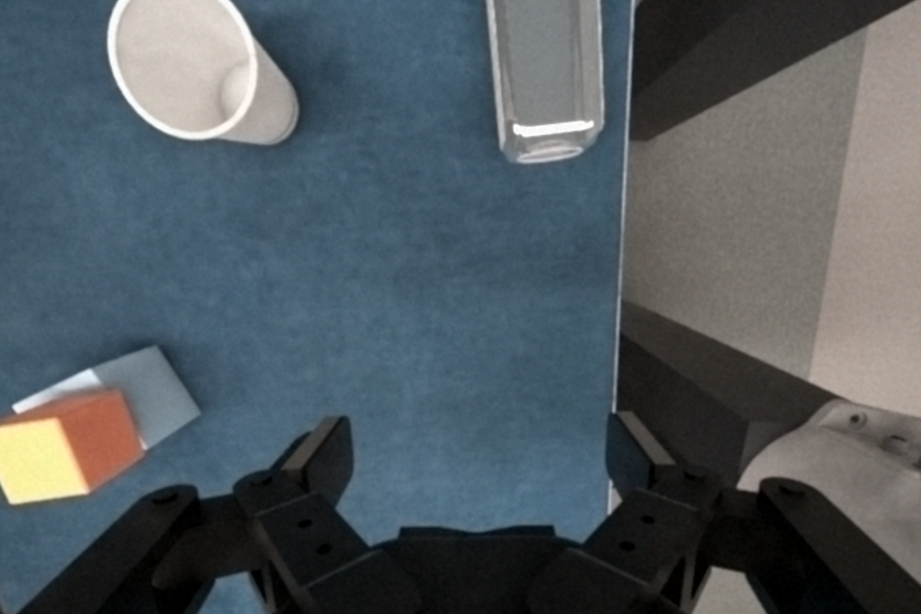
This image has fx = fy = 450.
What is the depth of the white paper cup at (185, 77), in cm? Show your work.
Actual size: about 7.3 cm
Edge pixels: (138, 111), (249, 32)
Size in the image = sqrt((249 - 138)^2 + (111 - 32)^2) = 136 px
Distance from the camera = focal length * actual size / size in the image = 450 * 7.3 / 136 = 24.2 cm
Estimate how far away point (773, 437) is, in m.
0.388
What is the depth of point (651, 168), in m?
1.026
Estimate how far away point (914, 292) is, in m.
1.107
